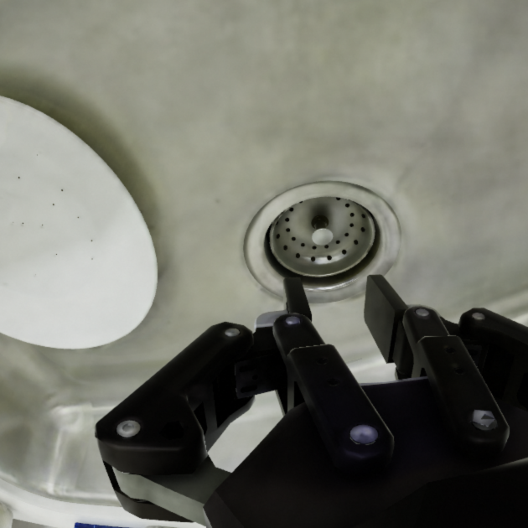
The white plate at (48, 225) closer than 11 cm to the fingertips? No.
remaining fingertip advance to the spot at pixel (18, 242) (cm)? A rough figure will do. About 11 cm.
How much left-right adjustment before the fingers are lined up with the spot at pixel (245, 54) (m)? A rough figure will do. Left: 0.04 m.
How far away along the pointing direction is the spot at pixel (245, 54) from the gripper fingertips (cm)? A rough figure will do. About 7 cm.
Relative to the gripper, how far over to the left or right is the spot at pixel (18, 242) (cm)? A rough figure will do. Left: 21 cm.
